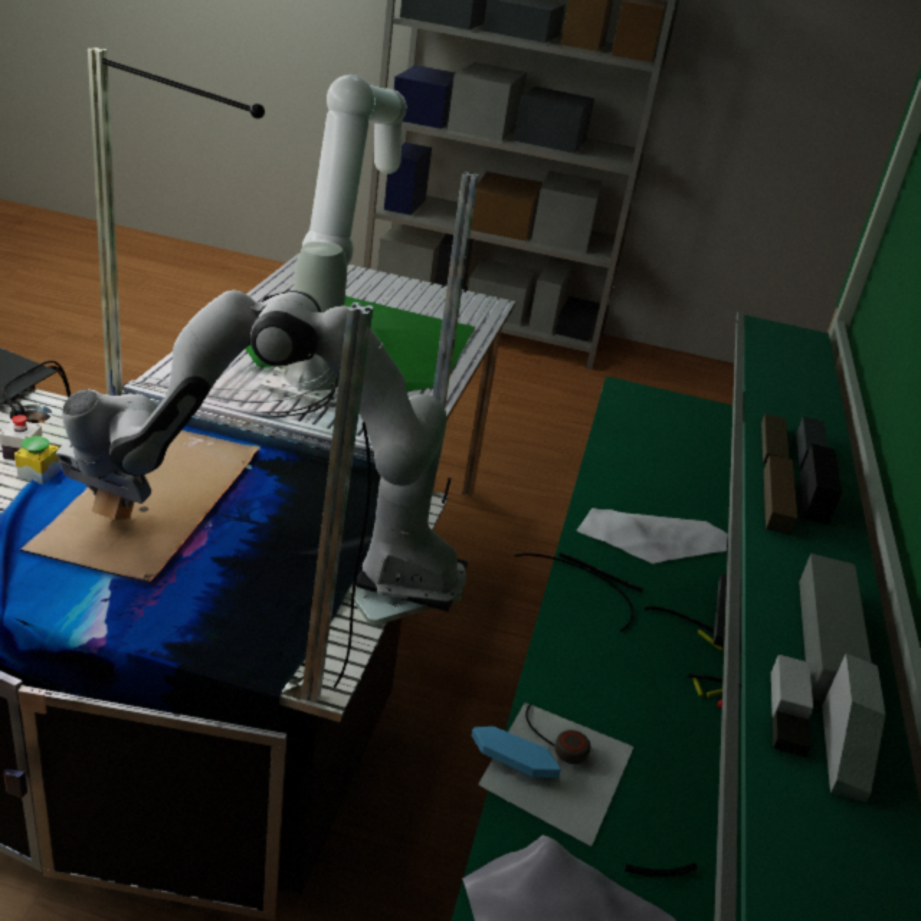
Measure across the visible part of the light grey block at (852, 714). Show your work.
Physical span: about 20.6 cm
Opposite edges: (838, 794), (863, 660)
Span in the image = sqrt((863 - 838)^2 + (794 - 660)^2) = 136 px
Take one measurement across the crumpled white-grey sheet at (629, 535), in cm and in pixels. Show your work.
Physical span: about 37.1 cm
Opposite edges: (577, 529), (726, 548)
Span in the image = sqrt((726 - 577)^2 + (548 - 529)^2) = 150 px
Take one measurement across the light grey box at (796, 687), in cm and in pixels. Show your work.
Physical span: about 6.0 cm
Opposite edges: (771, 687), (811, 687)
Span in the image = 811 - 771 = 40 px
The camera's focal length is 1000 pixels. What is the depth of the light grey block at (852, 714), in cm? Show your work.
Depth = focal length * physical span / span in the image = 1000 * 20.6 / 136 = 151.5 cm
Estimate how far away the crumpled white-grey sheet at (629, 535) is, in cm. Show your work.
Depth = focal length * physical span / span in the image = 1000 * 37.1 / 150 = 247.3 cm
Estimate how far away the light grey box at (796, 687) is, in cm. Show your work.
Depth = focal length * physical span / span in the image = 1000 * 6.0 / 40 = 150.0 cm
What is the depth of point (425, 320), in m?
3.26
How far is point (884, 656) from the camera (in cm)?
170.0
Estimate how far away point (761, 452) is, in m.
2.26
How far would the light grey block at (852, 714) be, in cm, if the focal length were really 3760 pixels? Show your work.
Depth = focal length * physical span / span in the image = 3760 * 20.6 / 136 = 569.5 cm
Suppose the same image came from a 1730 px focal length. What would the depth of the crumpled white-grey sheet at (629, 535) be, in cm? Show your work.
Depth = focal length * physical span / span in the image = 1730 * 37.1 / 150 = 427.9 cm
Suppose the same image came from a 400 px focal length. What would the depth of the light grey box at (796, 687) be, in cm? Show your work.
Depth = focal length * physical span / span in the image = 400 * 6.0 / 40 = 60.0 cm
